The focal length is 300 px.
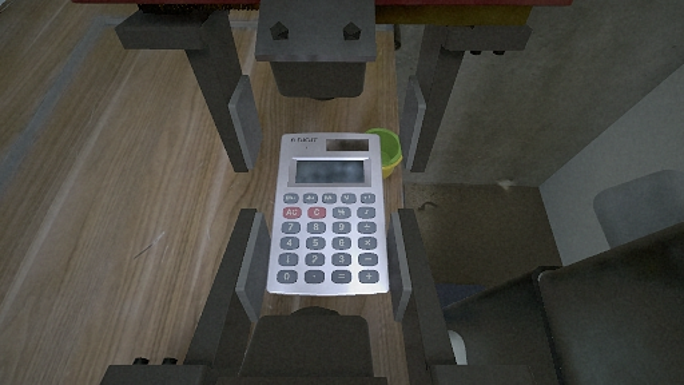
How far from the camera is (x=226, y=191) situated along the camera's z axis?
1.162ft

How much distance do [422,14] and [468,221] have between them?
1.287 metres

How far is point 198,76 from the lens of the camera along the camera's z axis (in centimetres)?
11.4

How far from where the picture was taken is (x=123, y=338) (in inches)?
11.14

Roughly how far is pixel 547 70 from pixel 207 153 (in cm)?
88.0

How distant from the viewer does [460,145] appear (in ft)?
3.643

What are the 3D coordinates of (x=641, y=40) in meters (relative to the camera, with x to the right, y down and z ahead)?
(0.716, -0.362, 0.726)

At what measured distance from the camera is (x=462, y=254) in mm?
1202

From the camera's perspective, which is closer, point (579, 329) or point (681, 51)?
point (579, 329)

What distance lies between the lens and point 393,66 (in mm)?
452

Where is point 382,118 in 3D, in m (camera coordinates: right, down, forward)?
(0.054, -0.099, 0.406)

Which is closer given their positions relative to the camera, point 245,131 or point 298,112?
point 245,131

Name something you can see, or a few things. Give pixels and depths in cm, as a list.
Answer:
- white pocket calculator [346, 185]: 15.6 cm

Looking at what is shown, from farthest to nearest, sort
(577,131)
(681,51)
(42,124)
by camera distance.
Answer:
1. (577,131)
2. (681,51)
3. (42,124)

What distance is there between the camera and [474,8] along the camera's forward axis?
0.094 metres

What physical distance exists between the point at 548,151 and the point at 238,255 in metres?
1.296

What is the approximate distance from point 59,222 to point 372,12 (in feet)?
1.384

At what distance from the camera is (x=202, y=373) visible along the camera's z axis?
81 mm
